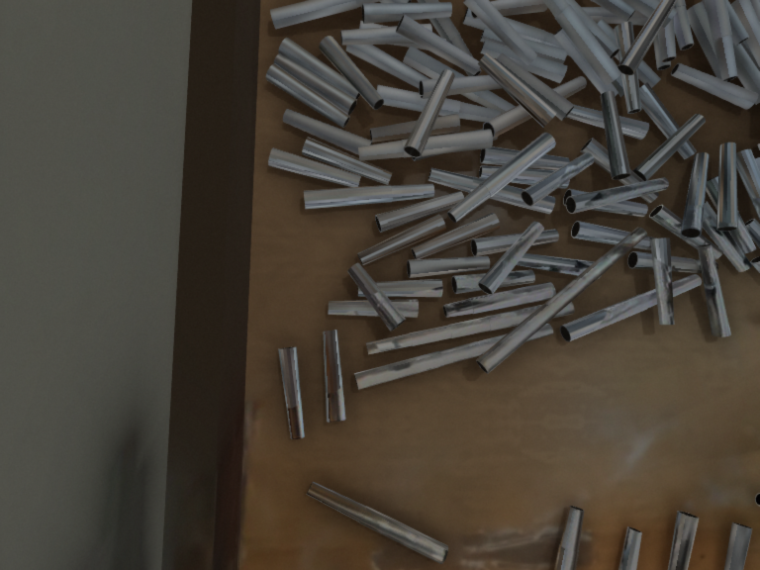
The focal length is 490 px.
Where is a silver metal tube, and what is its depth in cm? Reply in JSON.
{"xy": [502, 299], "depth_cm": 22.1}
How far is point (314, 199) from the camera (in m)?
0.218
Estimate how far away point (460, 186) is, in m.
0.228
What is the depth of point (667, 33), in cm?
23.7
